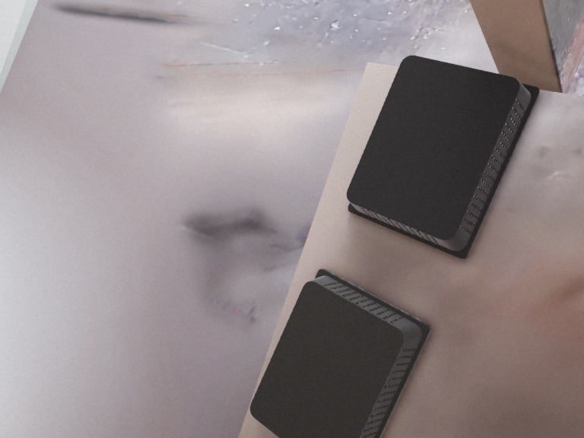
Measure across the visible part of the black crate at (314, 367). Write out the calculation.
Physical size ~ 29.2 cm
Opposite edges: (278, 342), (399, 399)
Apparent size = sqrt((399 - 278)**2 + (399 - 342)**2) = 134 px
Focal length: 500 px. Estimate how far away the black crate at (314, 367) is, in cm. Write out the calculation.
Distance = focal length * physical size / apparent size = 500 * 29.2 / 134 = 109.0 cm
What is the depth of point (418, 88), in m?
1.067
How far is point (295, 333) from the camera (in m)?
1.128
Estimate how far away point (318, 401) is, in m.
1.080
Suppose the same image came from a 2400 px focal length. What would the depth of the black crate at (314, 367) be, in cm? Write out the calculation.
Distance = focal length * physical size / apparent size = 2400 * 29.2 / 134 = 523.0 cm
